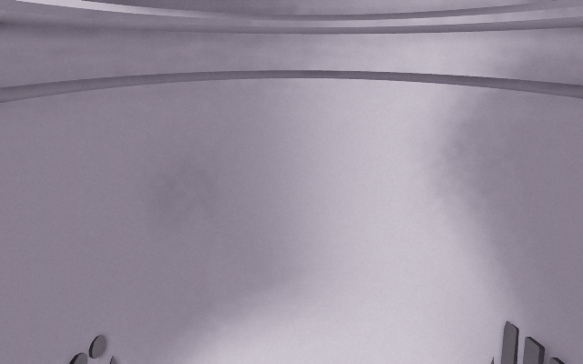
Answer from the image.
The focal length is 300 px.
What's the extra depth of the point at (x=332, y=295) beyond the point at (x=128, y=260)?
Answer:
The point at (x=332, y=295) sits 1.0 inches further back.
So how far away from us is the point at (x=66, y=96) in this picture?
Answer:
The camera is 1.5 inches from the point at (x=66, y=96).
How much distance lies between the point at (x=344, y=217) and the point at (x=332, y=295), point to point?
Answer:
Around 0.9 inches, point to point.
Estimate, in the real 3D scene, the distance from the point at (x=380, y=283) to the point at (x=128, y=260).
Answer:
It's about 2.0 inches.
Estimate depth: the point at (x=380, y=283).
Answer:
2.7 inches or so.
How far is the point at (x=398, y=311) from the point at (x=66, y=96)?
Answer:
Somewhere around 2.8 inches.
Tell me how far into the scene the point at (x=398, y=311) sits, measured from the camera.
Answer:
About 2.7 inches from the camera.
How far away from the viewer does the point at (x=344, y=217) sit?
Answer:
The camera is 2.6 inches from the point at (x=344, y=217).
